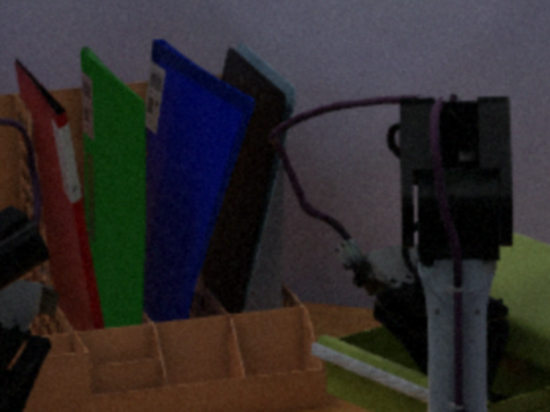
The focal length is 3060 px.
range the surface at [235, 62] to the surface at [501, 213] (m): 0.87
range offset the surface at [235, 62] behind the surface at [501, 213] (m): 0.83
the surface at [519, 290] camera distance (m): 2.88
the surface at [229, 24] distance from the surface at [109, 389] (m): 0.51
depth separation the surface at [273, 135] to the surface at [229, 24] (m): 0.63
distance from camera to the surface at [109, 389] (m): 3.09
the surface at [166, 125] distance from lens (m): 3.24
